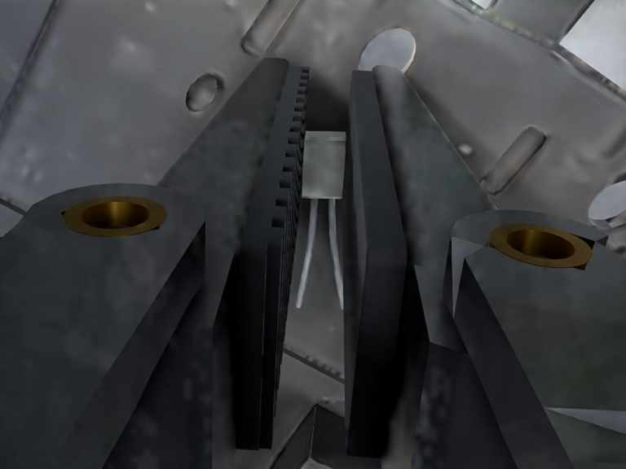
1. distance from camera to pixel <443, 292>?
45 mm.
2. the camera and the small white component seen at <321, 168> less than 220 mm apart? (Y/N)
Y.
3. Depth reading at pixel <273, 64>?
105 mm.
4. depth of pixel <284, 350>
133 mm.
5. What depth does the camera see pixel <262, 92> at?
90 mm.
